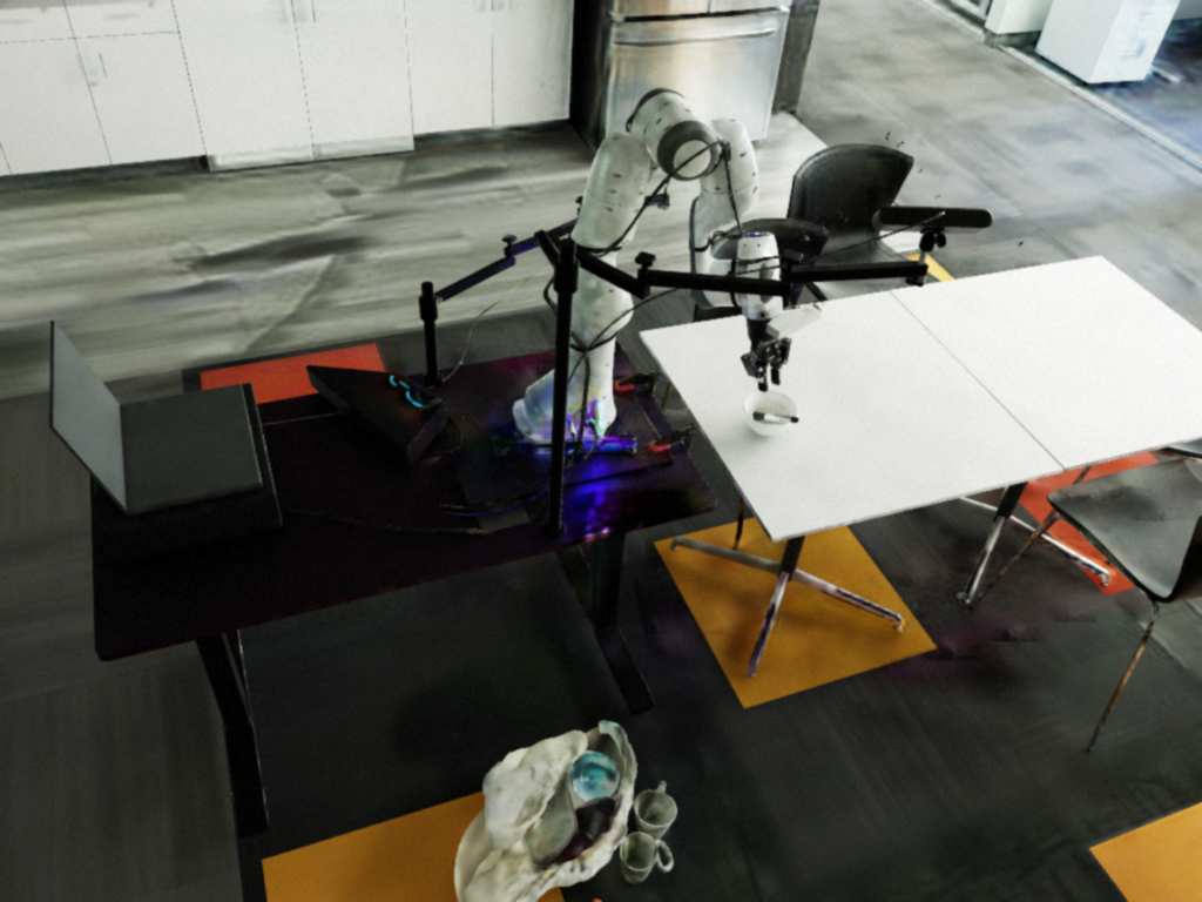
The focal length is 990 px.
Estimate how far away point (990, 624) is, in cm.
286.0
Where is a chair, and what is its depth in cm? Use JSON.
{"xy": [1119, 517], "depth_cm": 258.5}
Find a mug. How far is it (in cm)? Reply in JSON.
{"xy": [660, 815], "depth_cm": 234.0}
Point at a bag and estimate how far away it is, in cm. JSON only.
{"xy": [582, 787], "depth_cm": 231.6}
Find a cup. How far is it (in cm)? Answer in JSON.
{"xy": [640, 852], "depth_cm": 226.5}
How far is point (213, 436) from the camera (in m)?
1.93
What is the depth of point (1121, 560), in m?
2.43
